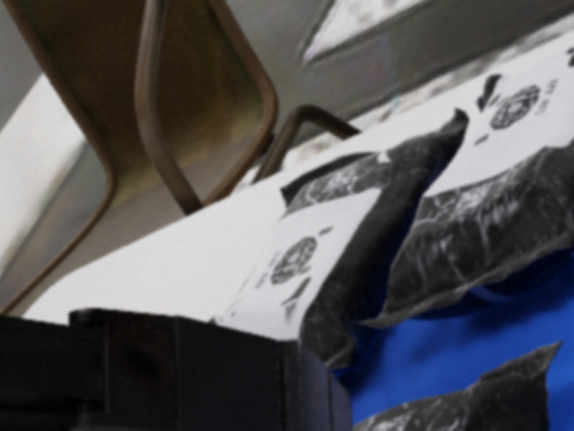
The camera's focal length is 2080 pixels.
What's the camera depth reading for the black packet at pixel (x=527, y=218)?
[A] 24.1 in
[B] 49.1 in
[A]
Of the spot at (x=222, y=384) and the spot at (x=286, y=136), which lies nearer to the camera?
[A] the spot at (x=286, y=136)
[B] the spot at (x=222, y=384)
[B]
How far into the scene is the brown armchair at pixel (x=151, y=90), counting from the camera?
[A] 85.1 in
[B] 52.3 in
[A]
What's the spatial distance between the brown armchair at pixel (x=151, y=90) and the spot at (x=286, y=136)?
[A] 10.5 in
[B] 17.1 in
[A]
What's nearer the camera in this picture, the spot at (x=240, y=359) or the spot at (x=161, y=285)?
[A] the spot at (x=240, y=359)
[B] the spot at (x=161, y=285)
[A]
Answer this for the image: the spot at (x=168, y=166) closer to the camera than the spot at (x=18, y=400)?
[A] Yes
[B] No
[B]
